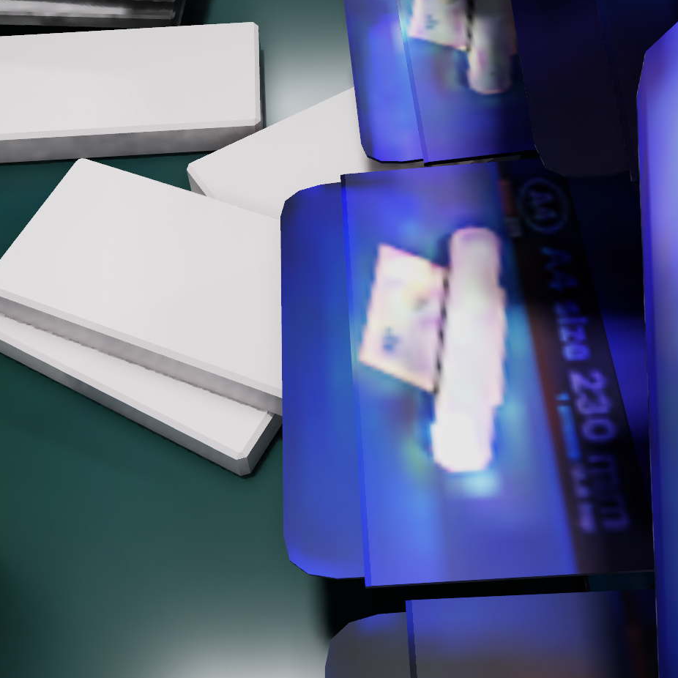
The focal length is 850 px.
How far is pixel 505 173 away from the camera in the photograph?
256 mm

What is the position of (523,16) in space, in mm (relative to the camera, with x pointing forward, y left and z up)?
(205, -44, 77)

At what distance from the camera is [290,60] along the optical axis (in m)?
0.386

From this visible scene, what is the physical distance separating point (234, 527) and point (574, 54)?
0.167 m

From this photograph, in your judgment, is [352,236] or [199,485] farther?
[199,485]

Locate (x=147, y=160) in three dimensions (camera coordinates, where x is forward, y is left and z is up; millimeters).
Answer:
(354, 79, 74)

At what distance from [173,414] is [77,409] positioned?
4.1 cm

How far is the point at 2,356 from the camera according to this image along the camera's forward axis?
0.303 m

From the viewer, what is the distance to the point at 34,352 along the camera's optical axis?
0.937 ft

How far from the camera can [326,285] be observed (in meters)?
0.239

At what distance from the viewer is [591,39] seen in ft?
0.648

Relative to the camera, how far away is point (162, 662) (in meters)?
0.246

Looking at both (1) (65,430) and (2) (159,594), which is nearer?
(2) (159,594)

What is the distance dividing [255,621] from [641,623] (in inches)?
4.50

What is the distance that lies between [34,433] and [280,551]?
0.094 meters

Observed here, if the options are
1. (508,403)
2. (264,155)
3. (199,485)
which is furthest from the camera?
(264,155)

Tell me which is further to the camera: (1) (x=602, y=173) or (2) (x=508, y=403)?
(2) (x=508, y=403)

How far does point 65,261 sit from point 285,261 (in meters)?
0.086

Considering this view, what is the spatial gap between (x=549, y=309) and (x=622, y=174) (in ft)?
0.180

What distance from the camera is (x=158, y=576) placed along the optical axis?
26.0 centimetres

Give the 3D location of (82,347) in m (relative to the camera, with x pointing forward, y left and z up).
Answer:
(0.286, 0.086, -0.003)

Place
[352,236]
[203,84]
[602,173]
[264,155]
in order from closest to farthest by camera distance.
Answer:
[602,173] < [352,236] < [264,155] < [203,84]

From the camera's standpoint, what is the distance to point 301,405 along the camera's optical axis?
22.0 cm
